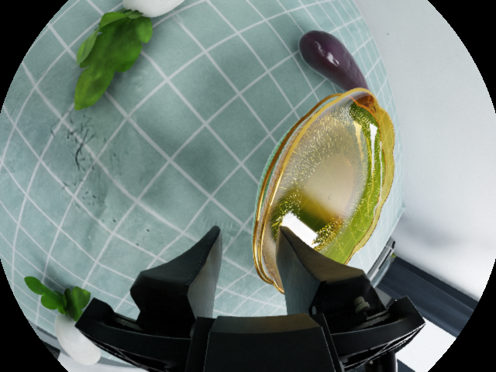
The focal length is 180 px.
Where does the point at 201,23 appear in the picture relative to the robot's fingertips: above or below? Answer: above
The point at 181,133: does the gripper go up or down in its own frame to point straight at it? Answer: up
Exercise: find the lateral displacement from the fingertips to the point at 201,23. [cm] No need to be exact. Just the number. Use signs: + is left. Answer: 4
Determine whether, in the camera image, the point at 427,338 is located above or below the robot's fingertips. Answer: below
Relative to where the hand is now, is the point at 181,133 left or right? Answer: left
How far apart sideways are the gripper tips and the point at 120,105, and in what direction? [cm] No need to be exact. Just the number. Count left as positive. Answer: 9
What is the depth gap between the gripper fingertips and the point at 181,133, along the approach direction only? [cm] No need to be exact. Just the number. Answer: 3
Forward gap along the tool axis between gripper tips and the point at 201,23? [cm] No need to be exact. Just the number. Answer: 3
